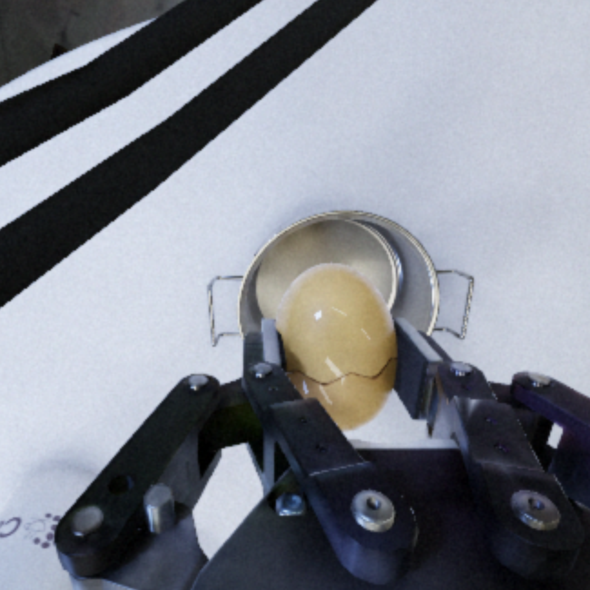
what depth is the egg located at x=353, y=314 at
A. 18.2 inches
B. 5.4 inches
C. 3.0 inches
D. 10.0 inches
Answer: B. 5.4 inches
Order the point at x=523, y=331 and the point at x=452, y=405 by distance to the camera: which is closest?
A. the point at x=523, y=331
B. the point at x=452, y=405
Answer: B. the point at x=452, y=405
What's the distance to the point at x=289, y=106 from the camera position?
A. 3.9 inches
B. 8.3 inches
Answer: B. 8.3 inches
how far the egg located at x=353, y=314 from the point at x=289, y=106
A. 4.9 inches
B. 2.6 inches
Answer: A. 4.9 inches
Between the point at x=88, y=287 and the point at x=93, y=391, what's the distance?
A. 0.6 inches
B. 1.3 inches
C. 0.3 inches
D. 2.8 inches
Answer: D. 2.8 inches
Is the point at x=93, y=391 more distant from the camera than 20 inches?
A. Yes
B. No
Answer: B. No
